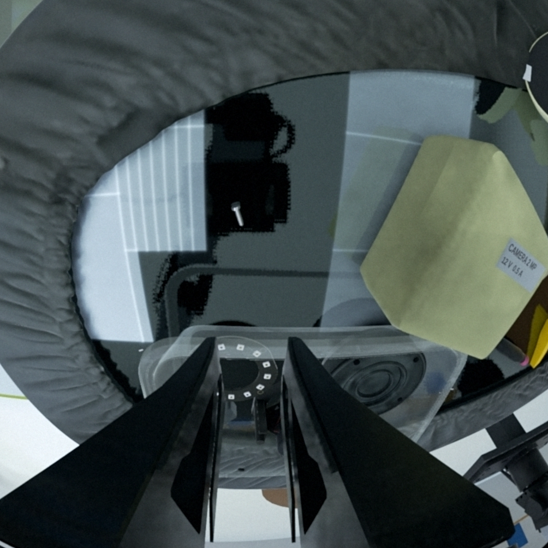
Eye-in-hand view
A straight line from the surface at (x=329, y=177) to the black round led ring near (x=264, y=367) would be 115 millimeters long.
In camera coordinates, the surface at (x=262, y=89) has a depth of 118 millimeters.
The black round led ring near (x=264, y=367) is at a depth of 182 millimeters.
